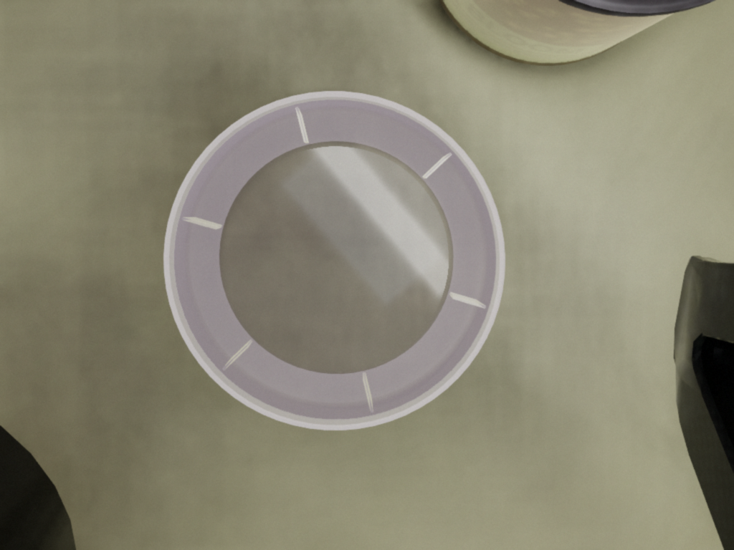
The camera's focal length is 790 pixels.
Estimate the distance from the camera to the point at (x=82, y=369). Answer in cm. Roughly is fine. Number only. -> 18
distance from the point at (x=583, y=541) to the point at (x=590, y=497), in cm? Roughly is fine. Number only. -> 1
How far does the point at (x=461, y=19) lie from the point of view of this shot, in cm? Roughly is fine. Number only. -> 17
